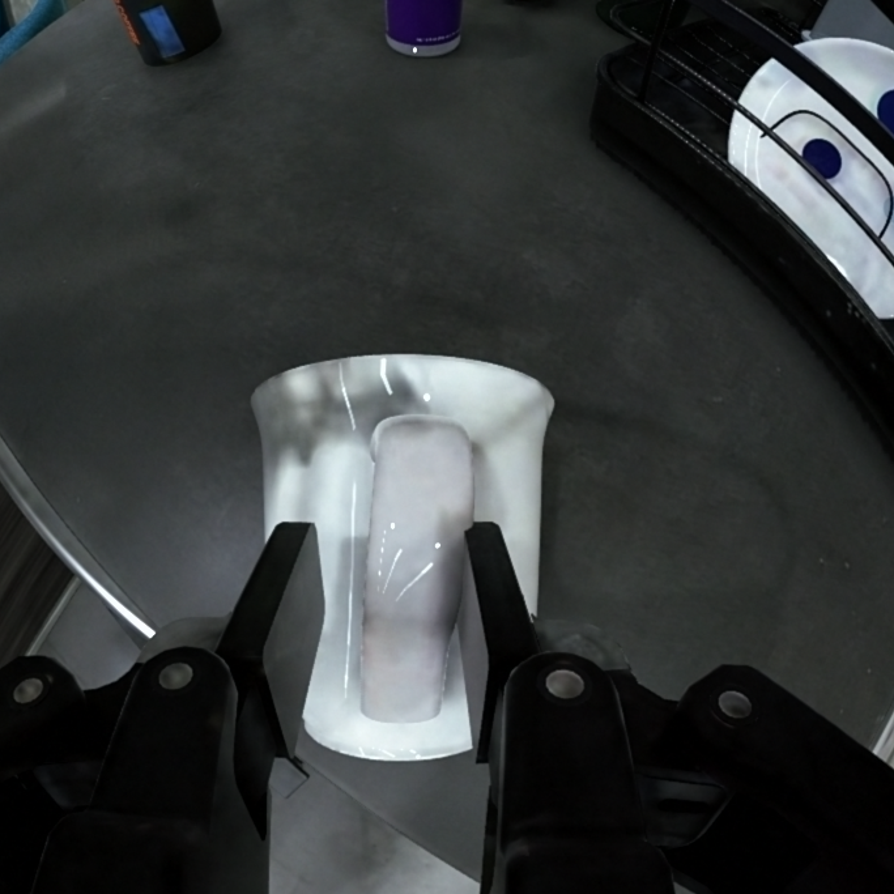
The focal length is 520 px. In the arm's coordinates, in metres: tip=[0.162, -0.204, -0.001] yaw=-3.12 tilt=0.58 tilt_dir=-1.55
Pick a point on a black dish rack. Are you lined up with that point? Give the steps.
Black dish rack: at (654, 128)
Where the gripper would land: (392, 566)
Gap right in the picture ≈ 0.118 m
Gap up in the picture ≈ 0.201 m
Picture right, in the arm's axes = (cos(yaw), sin(yaw)) = (cos(-3.12), sin(-3.12)) = (-1.000, -0.022)
Picture up, in the arm's axes = (-sin(yaw), cos(yaw)) = (0.022, -1.000)
Move = gap right × picture right + gap up × picture up = 0.118 × (-1.000, -0.022) + 0.201 × (0.022, -1.000) = (-0.114, -0.204) m
Goal = tip + move = (0.162, -0.204) + (-0.114, -0.204) = (0.048, -0.408) m
Length of the move = √((-0.114)² + (-0.204)²) = 0.234 m
Lined up (within 0.02 m)? 0.234 ≥ 0.02, so no
